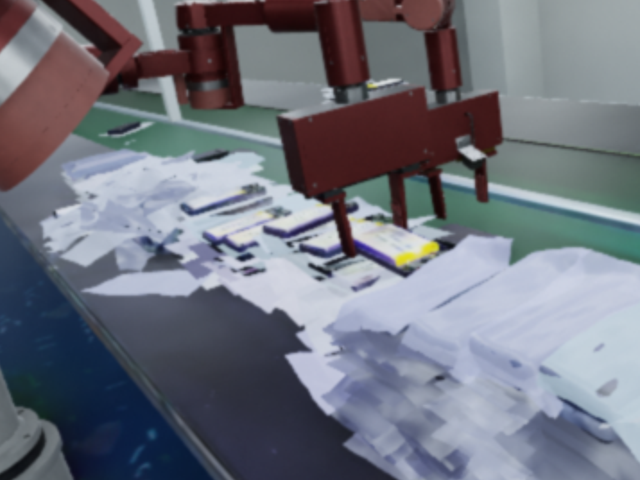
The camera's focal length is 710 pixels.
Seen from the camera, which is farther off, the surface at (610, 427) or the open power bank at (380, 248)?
The open power bank at (380, 248)

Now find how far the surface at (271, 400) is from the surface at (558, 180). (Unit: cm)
About 82.7 cm

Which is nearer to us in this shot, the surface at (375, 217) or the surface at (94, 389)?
The surface at (375, 217)

